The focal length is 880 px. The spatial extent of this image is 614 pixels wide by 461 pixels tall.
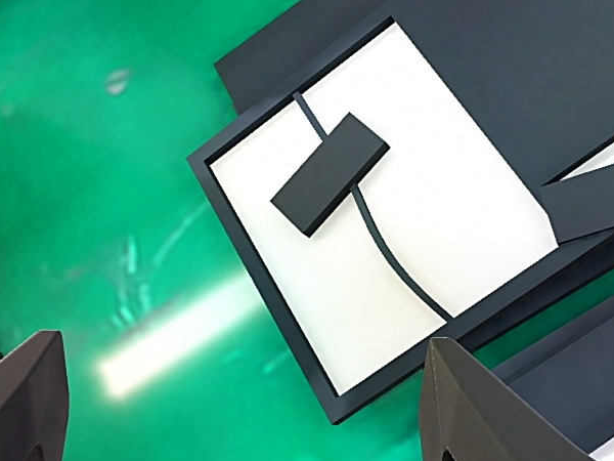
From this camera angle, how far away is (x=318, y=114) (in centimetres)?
26.2

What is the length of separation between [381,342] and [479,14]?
3.72 inches

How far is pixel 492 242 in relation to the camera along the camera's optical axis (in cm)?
23.1

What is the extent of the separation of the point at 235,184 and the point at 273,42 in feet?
0.157

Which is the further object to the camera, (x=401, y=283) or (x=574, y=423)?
(x=401, y=283)

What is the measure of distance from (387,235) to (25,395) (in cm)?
15.7

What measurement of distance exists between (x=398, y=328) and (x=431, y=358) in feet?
0.389

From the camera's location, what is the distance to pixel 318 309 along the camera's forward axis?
24.5cm

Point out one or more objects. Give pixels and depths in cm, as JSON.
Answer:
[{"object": "dark rectangular block", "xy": [359, 141], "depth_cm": 24.7}]

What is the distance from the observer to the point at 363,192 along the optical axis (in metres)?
0.249

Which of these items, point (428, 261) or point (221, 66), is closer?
point (428, 261)

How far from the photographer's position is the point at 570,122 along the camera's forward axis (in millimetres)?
226

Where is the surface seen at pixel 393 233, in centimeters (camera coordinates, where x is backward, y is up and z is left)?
(-24.2, -0.1, -2.4)

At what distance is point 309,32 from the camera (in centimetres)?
27.1

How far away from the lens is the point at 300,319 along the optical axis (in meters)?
0.246

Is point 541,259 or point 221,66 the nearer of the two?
point 541,259

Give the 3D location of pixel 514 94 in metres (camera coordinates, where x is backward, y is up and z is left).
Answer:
(-0.234, 0.036, -0.055)

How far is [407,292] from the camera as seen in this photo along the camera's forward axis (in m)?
0.236
